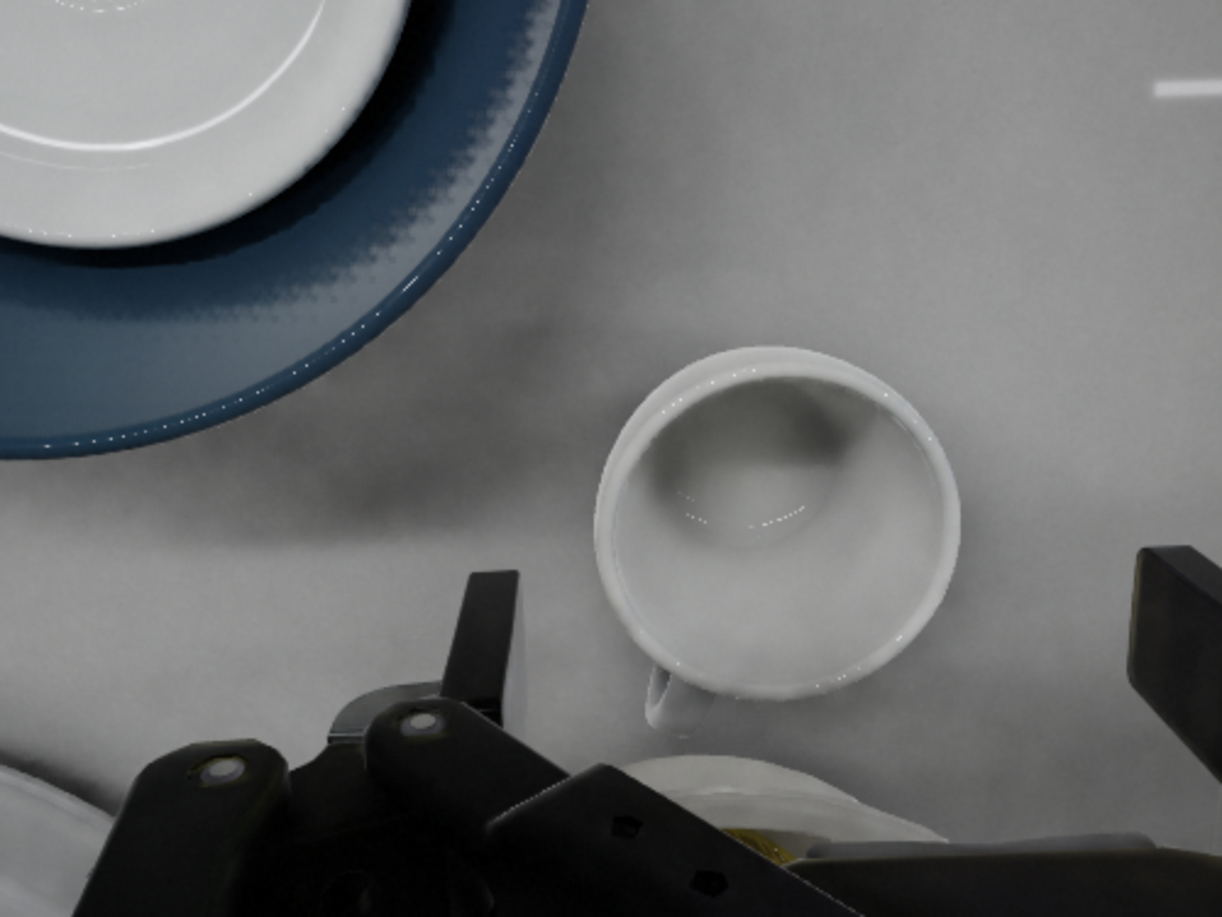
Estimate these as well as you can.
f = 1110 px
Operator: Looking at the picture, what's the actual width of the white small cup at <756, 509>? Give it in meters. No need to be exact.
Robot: Approx. 0.06 metres.
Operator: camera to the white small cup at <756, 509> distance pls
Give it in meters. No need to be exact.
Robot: Approx. 0.23 metres.
